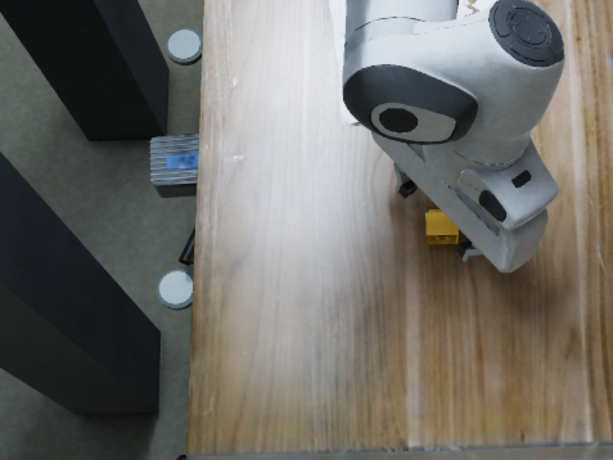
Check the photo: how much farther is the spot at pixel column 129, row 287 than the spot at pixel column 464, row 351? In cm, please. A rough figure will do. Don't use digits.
Ninety-eight centimetres

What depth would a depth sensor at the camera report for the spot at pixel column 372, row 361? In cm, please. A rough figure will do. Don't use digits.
One hundred twenty centimetres

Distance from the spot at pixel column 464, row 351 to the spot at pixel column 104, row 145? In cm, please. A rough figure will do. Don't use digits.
One hundred twenty-two centimetres

